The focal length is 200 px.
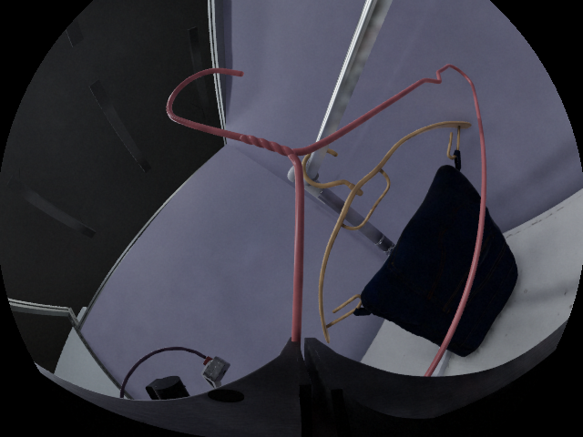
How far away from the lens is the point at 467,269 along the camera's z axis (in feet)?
0.679

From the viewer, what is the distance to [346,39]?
0.885ft

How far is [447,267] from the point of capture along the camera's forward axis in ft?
0.687

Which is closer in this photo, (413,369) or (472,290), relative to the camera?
(472,290)

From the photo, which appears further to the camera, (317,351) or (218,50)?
(218,50)

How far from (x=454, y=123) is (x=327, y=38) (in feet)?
0.936

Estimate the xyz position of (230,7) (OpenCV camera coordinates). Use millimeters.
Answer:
(-153, -532, 296)

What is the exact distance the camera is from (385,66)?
27.4 centimetres

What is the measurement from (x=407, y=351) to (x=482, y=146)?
50.0 cm

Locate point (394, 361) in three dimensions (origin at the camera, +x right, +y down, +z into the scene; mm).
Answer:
(268, 372, 386)

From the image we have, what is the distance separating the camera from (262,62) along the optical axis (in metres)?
0.417

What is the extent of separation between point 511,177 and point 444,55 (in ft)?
0.873

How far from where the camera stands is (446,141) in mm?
305

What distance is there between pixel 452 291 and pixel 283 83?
56.6cm

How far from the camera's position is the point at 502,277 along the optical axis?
7.90 inches

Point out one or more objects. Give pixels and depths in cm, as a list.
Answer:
- clothes rack [349, 76]: 14.4 cm
- pink hanger [236, 137]: 9.8 cm
- beige hanger [358, 186]: 26.8 cm

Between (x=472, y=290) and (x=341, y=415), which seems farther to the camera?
(x=472, y=290)

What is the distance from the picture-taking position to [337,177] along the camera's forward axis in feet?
1.935
